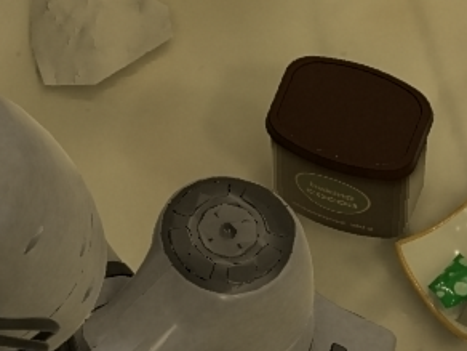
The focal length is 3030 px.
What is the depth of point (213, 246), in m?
1.544
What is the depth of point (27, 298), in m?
1.312
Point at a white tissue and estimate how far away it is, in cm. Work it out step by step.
Position in the image: (91, 29)
Opposite edges: (32, 16), (169, 16)
Span in the image = 169 − 32 = 137 px
Real span ≈ 9.1 cm
Distance from the camera = focal length × real span ÷ span in the image = 3030 × 9.1 ÷ 137 = 201.3 cm
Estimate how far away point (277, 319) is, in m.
1.573
